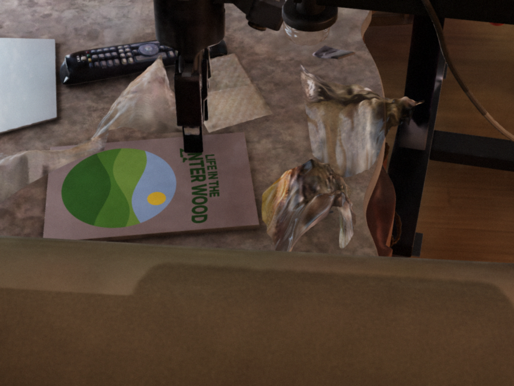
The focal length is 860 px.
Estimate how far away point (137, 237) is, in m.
0.910
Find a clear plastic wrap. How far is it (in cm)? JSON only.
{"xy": [12, 181], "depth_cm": 95.2}
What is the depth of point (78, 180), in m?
0.968
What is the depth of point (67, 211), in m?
0.933
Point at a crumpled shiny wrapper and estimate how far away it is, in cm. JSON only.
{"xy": [292, 194], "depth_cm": 90.7}
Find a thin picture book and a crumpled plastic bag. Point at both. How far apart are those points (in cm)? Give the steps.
Thin picture book: at (115, 190), depth ≈ 95.5 cm
Crumpled plastic bag: at (353, 117), depth ≈ 99.7 cm
Difference across the image ≈ 28.2 cm
Depth difference = 99.7 − 95.5 = 4.2 cm
Total distance = √(difference across the image² + depth difference²) = √(28.2² + 4.2²) = 28.5 cm
